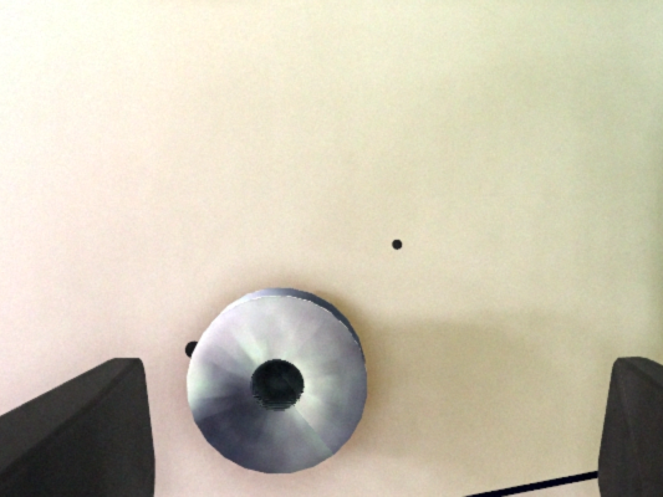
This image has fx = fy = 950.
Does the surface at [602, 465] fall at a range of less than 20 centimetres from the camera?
Yep
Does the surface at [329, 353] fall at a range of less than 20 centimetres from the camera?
Yep
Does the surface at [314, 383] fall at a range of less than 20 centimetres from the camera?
Yep
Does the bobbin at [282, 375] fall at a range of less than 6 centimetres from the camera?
Nope
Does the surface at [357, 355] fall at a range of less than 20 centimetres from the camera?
Yep
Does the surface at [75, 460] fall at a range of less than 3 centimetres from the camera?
Nope
